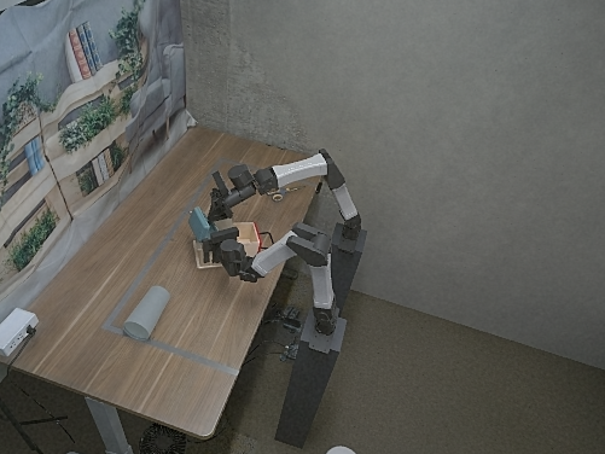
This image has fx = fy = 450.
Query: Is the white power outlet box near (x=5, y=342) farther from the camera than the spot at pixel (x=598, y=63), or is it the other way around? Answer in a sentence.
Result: From the camera's viewpoint, the farther of the white power outlet box near (x=5, y=342) and the spot at pixel (x=598, y=63) is the spot at pixel (x=598, y=63).
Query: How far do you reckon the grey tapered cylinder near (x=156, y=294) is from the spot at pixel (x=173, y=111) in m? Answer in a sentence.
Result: A string stretched from the grey tapered cylinder near (x=156, y=294) to the spot at pixel (x=173, y=111) would measure 1.04 metres.
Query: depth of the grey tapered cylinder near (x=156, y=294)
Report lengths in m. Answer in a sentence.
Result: Measured from the camera, the grey tapered cylinder near (x=156, y=294) is 1.47 metres away.
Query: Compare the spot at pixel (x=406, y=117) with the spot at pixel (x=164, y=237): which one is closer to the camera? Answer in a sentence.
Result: The spot at pixel (x=406, y=117) and the spot at pixel (x=164, y=237) differ in depth, and the closer of them is the spot at pixel (x=164, y=237).
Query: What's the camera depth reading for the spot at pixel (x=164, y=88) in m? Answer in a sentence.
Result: In camera coordinates, the spot at pixel (x=164, y=88) has a depth of 2.02 metres.
